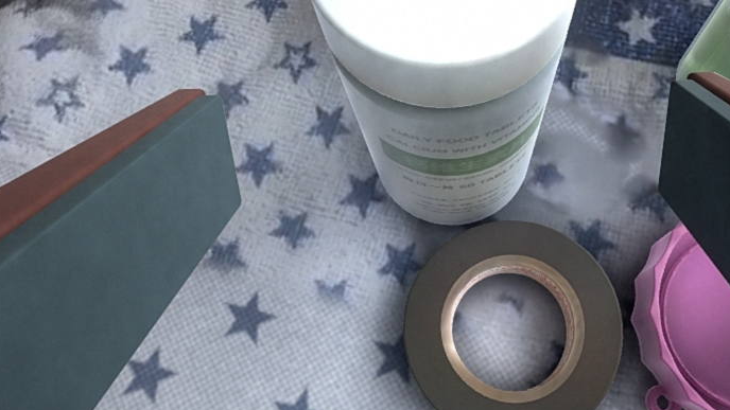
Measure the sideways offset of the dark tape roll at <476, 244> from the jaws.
My estimate is 0.8 cm to the right.
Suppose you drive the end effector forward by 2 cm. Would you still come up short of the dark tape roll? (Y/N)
Y
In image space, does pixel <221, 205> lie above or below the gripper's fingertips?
In the frame, pixel <221, 205> is below the gripper's fingertips.
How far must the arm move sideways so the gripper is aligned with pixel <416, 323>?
Estimate: 0.9 cm to the left.
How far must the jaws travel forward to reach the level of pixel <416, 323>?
Estimated 3.5 cm.
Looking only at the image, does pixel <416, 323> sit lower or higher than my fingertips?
Pixel <416, 323> is lower in the image.
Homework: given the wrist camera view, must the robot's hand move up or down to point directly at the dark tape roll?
Move the hand down.
